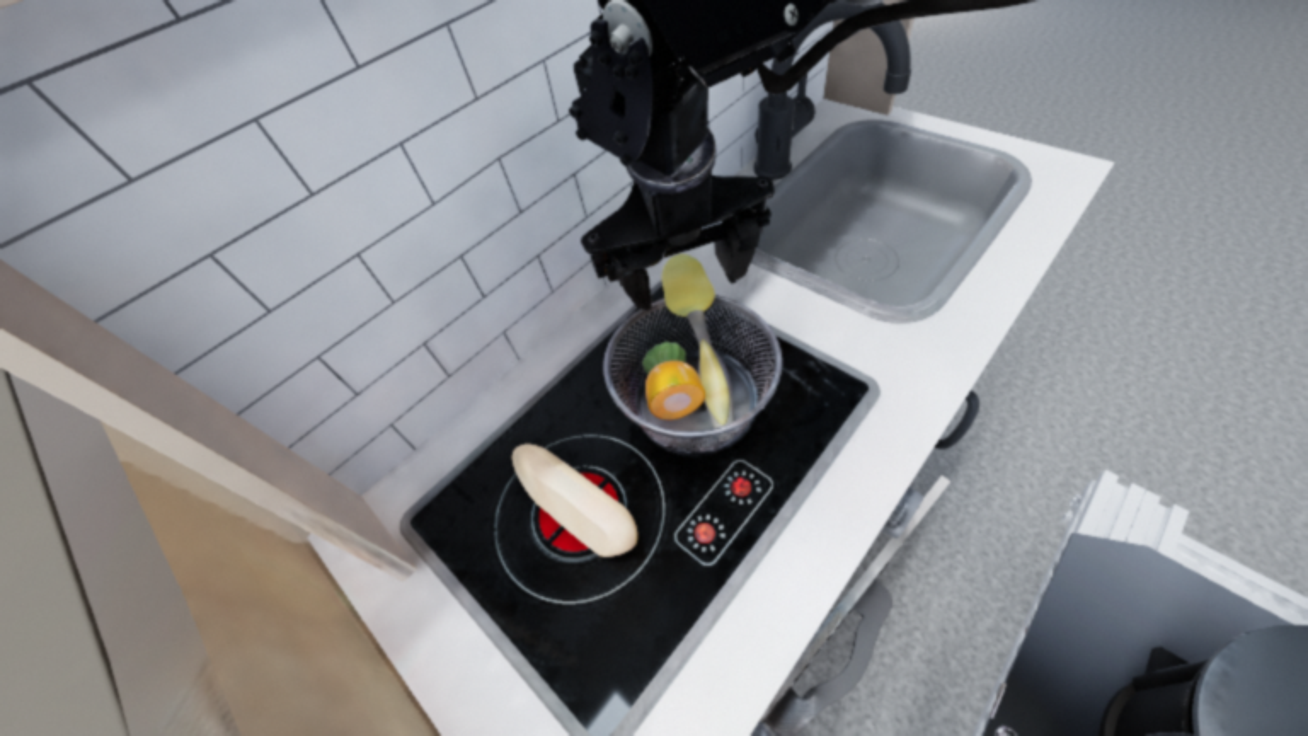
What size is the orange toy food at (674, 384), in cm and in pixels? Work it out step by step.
Real size ≈ 5.2 cm
Opposite edges: (670, 342), (678, 418)
Size in pixels = √((678 - 670)² + (418 - 342)²) = 76 px
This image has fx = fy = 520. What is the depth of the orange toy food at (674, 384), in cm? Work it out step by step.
Distance from the camera = focal length · real size / size in pixels = 520 · 5.2 / 76 = 35.6 cm
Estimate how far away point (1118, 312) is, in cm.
117.2
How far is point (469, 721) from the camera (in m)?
0.27
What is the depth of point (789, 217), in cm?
51.6
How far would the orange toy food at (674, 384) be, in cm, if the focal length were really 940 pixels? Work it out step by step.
Distance from the camera = focal length · real size / size in pixels = 940 · 5.2 / 76 = 64.3 cm
